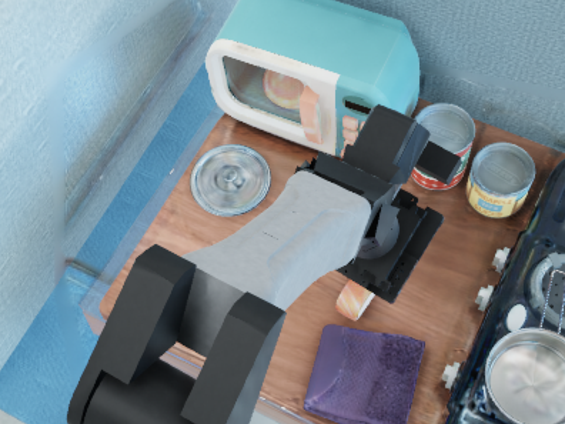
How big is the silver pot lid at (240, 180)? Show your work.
True size ≈ 9.6 cm
Edges: (189, 180), (271, 180)
Apparent size = 271 - 189 = 82 px
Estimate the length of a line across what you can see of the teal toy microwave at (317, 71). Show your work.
True size ≈ 23.4 cm
Edges: (215, 37), (416, 104)
Apparent size = √((416 - 215)² + (104 - 37)²) = 212 px
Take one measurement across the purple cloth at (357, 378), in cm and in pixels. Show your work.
True size ≈ 10.6 cm
Edges: (312, 367), (413, 393)
Apparent size = √((413 - 312)² + (393 - 367)²) = 104 px
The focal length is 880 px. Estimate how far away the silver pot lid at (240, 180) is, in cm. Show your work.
Depth = focal length · true size / apparent size = 880 · 9.6 / 82 = 103.0 cm
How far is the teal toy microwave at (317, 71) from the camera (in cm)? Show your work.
Depth = focal length · true size / apparent size = 880 · 23.4 / 212 = 97.1 cm
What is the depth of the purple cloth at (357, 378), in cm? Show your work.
Depth = focal length · true size / apparent size = 880 · 10.6 / 104 = 89.7 cm
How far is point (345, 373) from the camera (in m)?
0.907
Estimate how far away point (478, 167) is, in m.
0.967
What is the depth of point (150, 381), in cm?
50.4
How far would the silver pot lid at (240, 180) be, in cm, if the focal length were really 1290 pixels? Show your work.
Depth = focal length · true size / apparent size = 1290 · 9.6 / 82 = 151.0 cm
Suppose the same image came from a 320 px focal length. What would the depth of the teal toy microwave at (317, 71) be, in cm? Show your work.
Depth = focal length · true size / apparent size = 320 · 23.4 / 212 = 35.3 cm
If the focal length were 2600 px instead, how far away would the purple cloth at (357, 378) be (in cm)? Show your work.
Depth = focal length · true size / apparent size = 2600 · 10.6 / 104 = 265.0 cm
